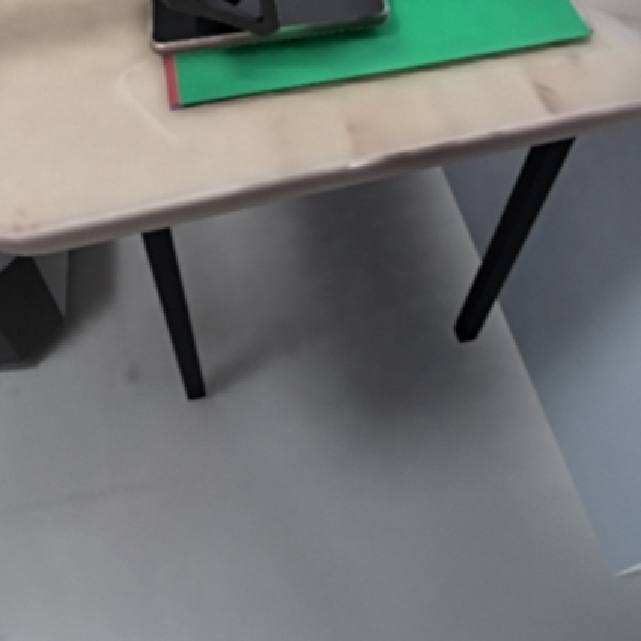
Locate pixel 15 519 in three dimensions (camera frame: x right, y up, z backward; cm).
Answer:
(-42.2, -26.3, -102.2)

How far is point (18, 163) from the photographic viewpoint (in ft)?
1.382

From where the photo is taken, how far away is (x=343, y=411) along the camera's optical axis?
3.665ft

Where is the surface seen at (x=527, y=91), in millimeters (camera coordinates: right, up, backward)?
(136, 155, -468)

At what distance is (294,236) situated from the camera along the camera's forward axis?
125.2 centimetres

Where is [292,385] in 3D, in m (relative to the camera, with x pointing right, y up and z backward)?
(-0.047, -0.088, -1.130)

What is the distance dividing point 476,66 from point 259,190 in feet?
0.590

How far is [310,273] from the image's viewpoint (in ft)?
4.005

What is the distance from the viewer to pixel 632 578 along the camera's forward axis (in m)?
1.040

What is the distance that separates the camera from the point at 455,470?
1.089 meters

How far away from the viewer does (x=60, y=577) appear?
0.996 meters

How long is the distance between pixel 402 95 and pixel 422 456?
721mm

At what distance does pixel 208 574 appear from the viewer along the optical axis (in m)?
1.009

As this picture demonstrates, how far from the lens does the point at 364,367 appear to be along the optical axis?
1.150 metres
